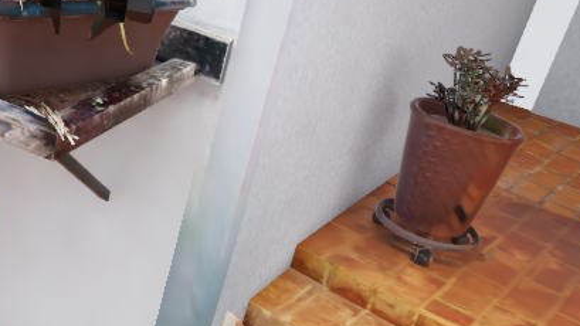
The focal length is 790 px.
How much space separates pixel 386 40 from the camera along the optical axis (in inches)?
91.05

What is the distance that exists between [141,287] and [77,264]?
17.6 centimetres

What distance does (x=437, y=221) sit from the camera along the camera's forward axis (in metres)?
2.44

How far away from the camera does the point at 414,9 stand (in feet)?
8.02

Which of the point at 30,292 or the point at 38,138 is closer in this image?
the point at 38,138

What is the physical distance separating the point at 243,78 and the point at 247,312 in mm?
768

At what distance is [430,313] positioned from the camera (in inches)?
85.49

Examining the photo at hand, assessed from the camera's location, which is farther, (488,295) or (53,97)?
(488,295)

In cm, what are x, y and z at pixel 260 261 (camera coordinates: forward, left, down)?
(209.4, 7.9, 26.0)

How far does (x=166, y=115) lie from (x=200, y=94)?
96 mm

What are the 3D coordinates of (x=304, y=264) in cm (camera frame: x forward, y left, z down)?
(234.4, -4.1, 29.8)

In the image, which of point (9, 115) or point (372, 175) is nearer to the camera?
point (9, 115)

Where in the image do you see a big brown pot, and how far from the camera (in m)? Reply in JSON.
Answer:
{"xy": [453, 165], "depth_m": 2.353}

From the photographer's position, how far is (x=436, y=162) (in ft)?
7.78

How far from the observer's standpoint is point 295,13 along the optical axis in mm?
1655

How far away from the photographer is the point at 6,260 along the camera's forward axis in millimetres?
1954

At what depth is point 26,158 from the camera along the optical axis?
6.063ft

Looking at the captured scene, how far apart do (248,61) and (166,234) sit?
17.63 inches
